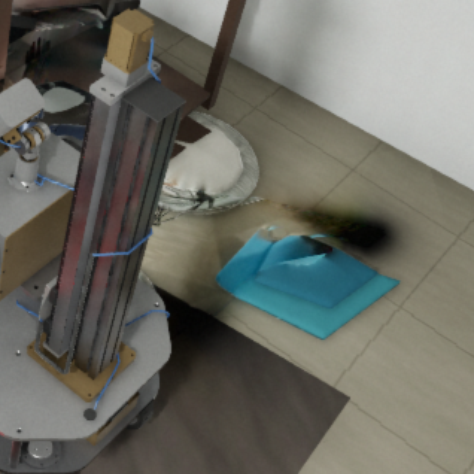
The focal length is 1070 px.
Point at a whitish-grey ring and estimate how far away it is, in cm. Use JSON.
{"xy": [237, 140], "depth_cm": 354.3}
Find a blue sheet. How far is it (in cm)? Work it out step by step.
Position in the image: (312, 266)
Edge pixels: (268, 254), (359, 287)
Size in the image = sqrt((359 - 268)^2 + (287 - 254)^2) = 97 px
Actual size: about 28.4 cm
Distance = focal length * actual size / size in the image = 1070 * 28.4 / 97 = 313.3 cm
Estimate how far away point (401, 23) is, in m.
3.415
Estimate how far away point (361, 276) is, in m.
3.192
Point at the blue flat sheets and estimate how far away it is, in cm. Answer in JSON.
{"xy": [266, 297], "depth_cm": 310.7}
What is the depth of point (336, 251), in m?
3.240
